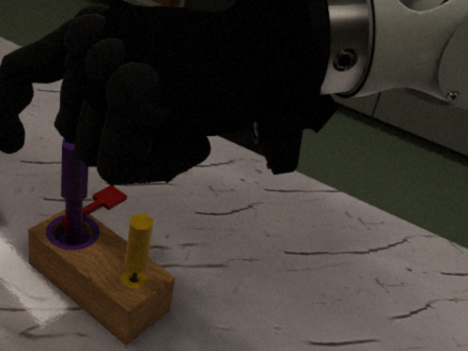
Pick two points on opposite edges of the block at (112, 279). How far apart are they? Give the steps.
True size ≈ 13.7 cm
Edges: (44, 221), (159, 319)
Size in pixels = √((159 − 44)² + (319 − 221)²) = 151 px
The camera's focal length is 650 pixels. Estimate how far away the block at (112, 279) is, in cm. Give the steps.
Depth = focal length × true size / size in pixels = 650 × 13.7 / 151 = 59.0 cm
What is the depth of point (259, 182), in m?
0.763
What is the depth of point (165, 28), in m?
0.324
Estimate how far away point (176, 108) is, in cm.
30.3
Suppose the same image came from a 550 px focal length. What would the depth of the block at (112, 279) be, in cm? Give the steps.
Depth = focal length × true size / size in pixels = 550 × 13.7 / 151 = 49.9 cm
